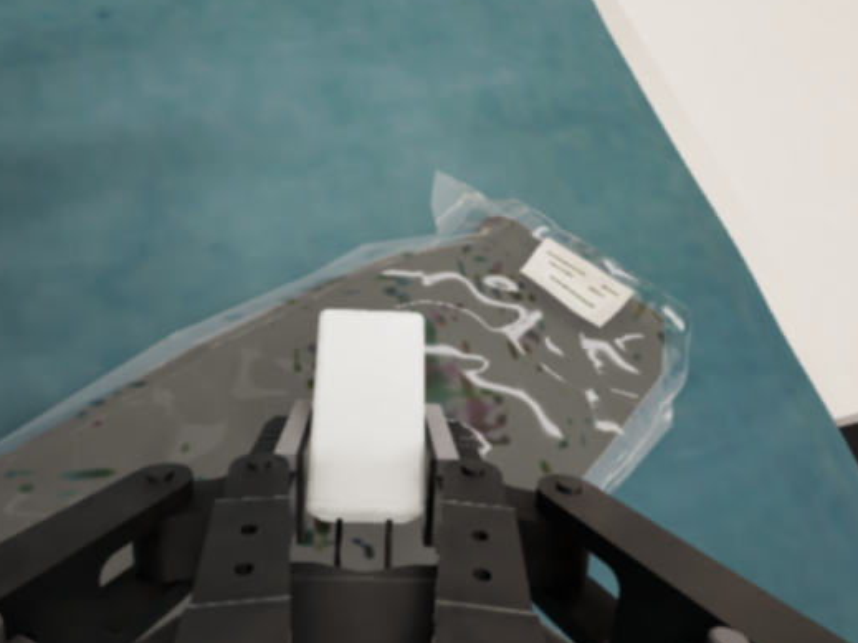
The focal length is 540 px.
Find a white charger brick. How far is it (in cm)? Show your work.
Position in the image: (382, 374)
Edge pixels: (364, 522), (371, 310)
Size in pixels = √((371 − 364)² + (522 − 310)²) = 212 px
Actual size ≈ 5.1 cm
Distance from the camera = focal length × actual size / size in pixels = 540 × 5.1 / 212 = 13.0 cm
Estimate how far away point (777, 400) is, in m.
0.219
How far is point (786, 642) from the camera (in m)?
0.071
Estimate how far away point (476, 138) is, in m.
0.259
